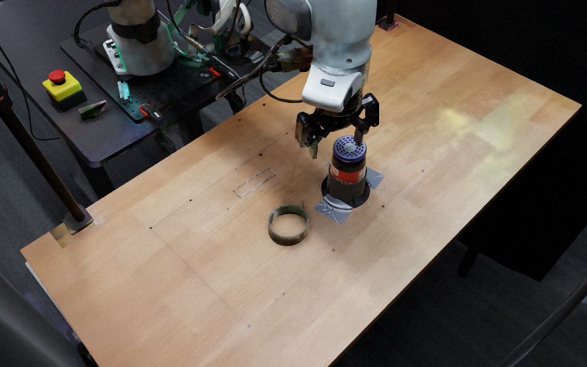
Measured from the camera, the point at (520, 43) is 1.26 meters away.
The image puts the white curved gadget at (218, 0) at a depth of 1.20 meters.
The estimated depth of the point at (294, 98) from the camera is 1.23 meters.
